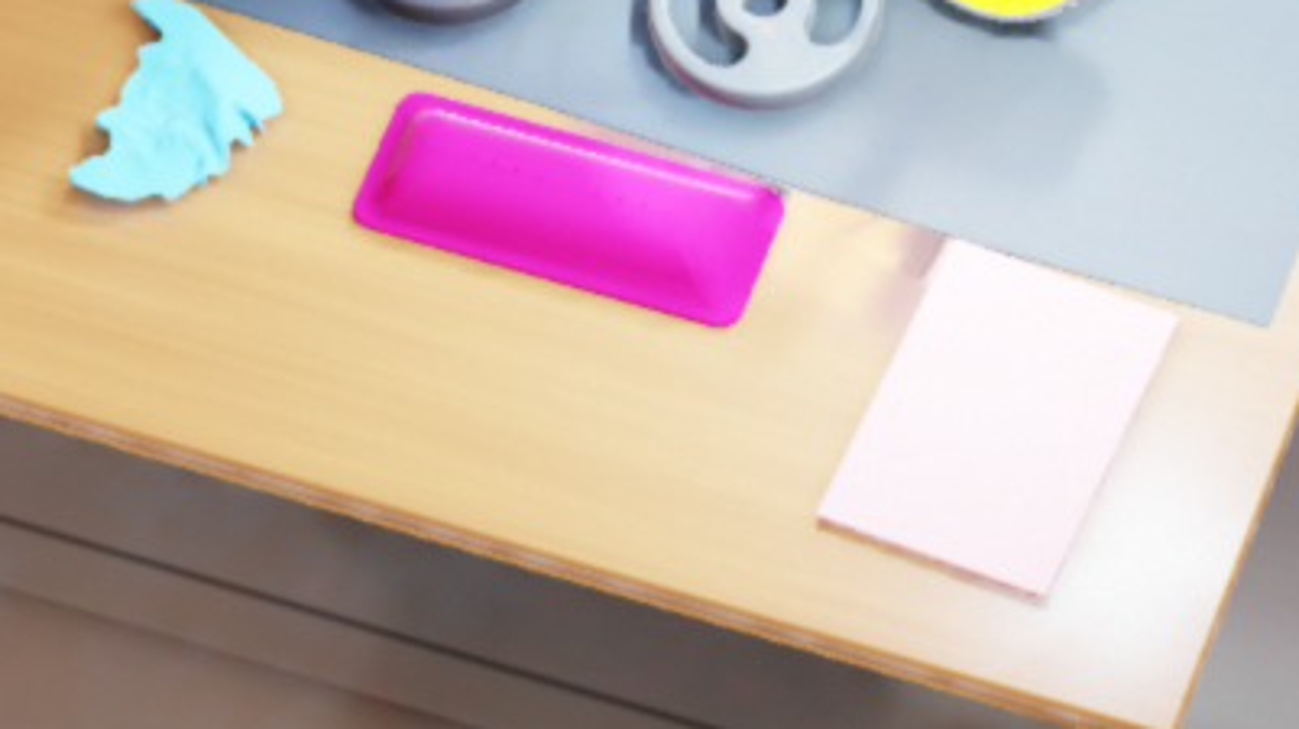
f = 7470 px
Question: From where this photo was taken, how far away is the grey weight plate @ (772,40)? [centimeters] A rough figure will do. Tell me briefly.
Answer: 461 centimetres, roughly.

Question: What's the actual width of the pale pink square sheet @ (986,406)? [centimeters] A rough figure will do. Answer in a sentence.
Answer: It measures about 15 centimetres.

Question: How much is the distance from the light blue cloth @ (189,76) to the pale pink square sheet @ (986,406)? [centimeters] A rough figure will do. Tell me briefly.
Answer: 55 centimetres

